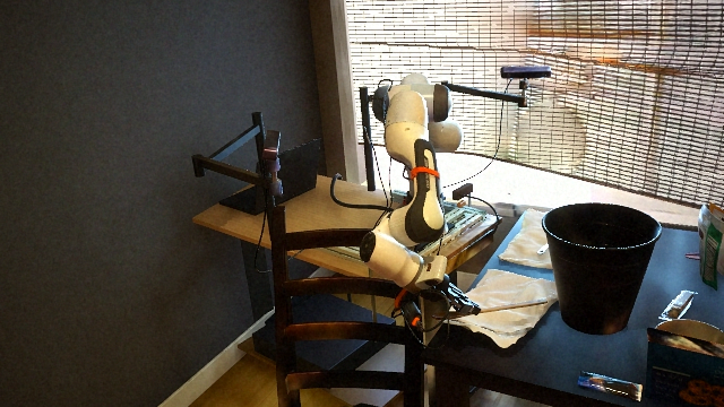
Need to know if the black chair located at 413,393 is further from the camera than the blue packet located at 608,382. yes
From where this photo was taken, how far away is the wrapped snack bar located at 681,301? I need it in feet. Just the number. 6
How far is the wooden utensil located at 541,302 from me, looking through this camera? I need it in feet. Just the number. 6
